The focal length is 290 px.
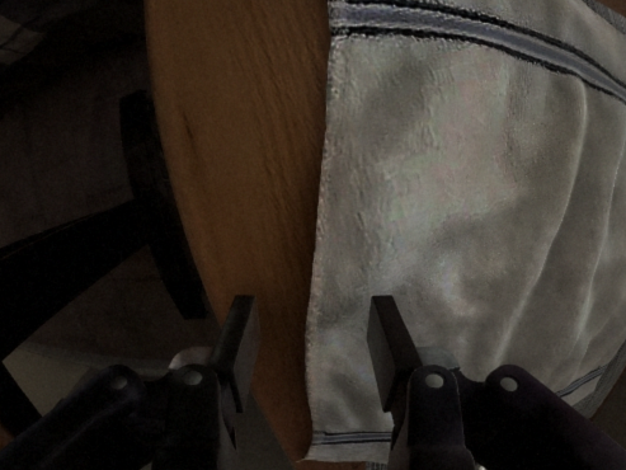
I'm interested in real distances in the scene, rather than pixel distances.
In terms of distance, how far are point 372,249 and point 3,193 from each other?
156.5 cm

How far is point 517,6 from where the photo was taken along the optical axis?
0.073 m

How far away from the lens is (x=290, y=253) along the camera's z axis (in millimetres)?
115

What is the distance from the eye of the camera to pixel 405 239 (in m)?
0.095

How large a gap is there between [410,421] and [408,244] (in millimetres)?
62

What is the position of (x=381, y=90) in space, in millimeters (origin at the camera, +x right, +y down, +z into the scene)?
(24, -50, 89)

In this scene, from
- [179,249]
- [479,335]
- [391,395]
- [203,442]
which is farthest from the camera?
[179,249]

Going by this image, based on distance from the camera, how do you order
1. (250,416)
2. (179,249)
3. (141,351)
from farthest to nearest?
(141,351) → (250,416) → (179,249)

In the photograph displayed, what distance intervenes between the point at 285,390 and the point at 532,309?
143 millimetres

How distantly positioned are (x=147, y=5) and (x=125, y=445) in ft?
0.526

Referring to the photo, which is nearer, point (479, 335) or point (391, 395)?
point (391, 395)

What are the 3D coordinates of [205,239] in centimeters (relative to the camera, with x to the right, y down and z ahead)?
(-4.5, 0.2, 11.3)

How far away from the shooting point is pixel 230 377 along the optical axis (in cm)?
6.4

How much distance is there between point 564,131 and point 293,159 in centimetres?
12.2

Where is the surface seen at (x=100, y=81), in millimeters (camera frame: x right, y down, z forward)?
(-658, -459, 615)

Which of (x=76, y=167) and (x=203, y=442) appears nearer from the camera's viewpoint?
(x=203, y=442)

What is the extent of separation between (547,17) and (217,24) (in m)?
0.148

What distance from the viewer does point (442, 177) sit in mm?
89

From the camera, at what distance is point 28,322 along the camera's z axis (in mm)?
221

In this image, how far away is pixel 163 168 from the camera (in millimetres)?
711

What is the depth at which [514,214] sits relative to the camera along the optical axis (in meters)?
0.105

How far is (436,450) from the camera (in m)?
0.036

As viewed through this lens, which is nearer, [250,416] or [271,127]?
[271,127]
